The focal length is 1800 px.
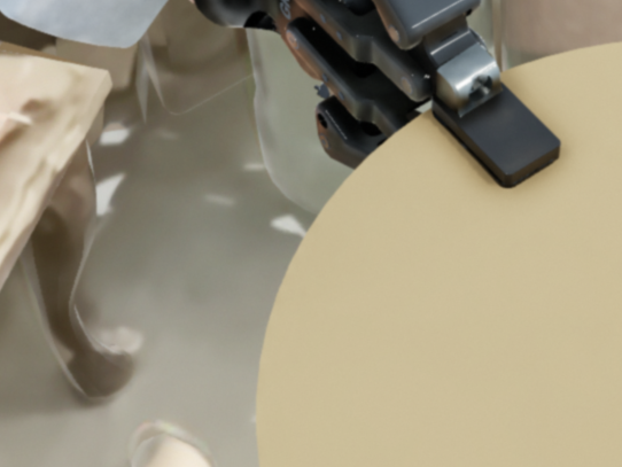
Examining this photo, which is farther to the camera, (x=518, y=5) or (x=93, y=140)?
(x=518, y=5)

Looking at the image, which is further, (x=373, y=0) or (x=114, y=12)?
(x=114, y=12)

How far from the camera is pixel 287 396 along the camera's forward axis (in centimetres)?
48.8

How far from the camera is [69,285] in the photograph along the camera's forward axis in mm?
1788

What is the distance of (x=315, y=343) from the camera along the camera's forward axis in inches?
19.55

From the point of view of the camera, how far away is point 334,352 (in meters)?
0.495

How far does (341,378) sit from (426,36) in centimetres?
10.7

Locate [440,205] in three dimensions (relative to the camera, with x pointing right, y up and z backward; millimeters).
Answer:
(38, 8, -522)

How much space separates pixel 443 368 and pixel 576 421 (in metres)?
0.039

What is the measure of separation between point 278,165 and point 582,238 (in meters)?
1.575

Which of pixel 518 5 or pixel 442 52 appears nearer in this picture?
pixel 442 52

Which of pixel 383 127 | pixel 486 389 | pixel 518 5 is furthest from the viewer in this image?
pixel 518 5

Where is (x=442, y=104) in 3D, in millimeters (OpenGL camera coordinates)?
(39, 38, -535)

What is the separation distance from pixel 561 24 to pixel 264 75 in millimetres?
339

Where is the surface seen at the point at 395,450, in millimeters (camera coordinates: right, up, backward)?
(22, -58, -478)

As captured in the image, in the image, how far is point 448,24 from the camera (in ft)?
1.739

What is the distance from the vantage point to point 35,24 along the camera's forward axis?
0.639 metres

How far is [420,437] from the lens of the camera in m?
0.480

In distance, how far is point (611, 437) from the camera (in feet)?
1.571

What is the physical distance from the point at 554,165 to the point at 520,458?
97 mm

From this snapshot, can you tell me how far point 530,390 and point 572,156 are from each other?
8.1 centimetres

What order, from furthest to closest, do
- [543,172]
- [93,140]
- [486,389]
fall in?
[93,140] → [543,172] → [486,389]

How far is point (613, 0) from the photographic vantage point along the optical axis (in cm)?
180.7
